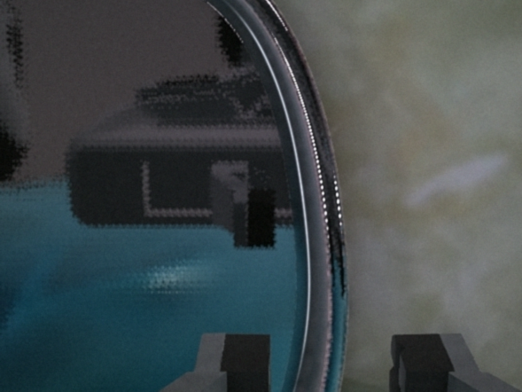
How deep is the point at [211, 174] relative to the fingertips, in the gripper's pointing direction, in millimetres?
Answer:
42 millimetres
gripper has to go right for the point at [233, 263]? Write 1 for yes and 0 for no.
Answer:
0
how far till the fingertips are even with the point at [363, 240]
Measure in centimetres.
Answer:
4.4 centimetres
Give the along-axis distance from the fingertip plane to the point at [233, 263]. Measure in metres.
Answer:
0.041 metres
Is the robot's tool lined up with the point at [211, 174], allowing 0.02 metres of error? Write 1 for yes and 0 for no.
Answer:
0
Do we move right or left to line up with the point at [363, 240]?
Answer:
right
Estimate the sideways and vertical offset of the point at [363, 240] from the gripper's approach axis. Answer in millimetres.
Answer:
right by 12 millimetres, up by 10 millimetres
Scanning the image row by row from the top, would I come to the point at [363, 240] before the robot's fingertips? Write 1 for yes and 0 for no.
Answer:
1
